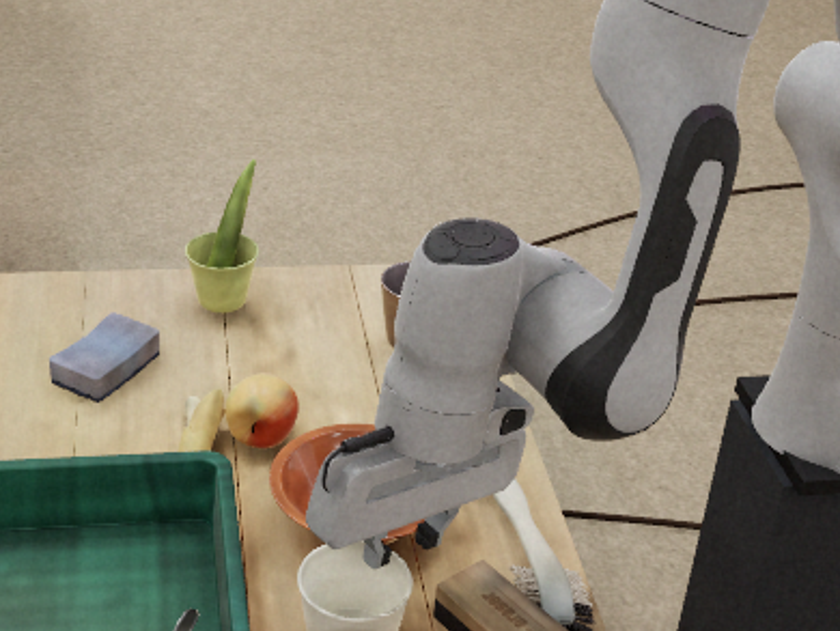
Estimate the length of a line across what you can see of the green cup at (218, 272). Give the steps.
True span ~ 6.5 cm
Endpoints: (192, 272), (252, 272)
Span in the image = 252 - 192 = 60 px
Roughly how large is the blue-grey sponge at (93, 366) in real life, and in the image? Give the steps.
True span ~ 11.6 cm
Endpoints: (62, 389), (149, 325)
Span in the image = sqrt((149 - 62)**2 + (389 - 325)**2) = 108 px
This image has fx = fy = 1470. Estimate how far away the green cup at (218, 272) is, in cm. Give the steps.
Distance from the camera = focal length * true span / span in the image = 1470 * 6.5 / 60 = 159.2 cm
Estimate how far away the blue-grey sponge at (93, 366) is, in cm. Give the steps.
Distance from the camera = focal length * true span / span in the image = 1470 * 11.6 / 108 = 157.9 cm
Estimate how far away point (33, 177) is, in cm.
281.7
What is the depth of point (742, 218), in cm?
279.4
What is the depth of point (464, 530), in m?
1.35
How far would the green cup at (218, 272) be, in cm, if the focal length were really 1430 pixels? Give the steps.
Distance from the camera = focal length * true span / span in the image = 1430 * 6.5 / 60 = 154.9 cm
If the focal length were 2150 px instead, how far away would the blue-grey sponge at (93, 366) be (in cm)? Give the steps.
Distance from the camera = focal length * true span / span in the image = 2150 * 11.6 / 108 = 230.9 cm
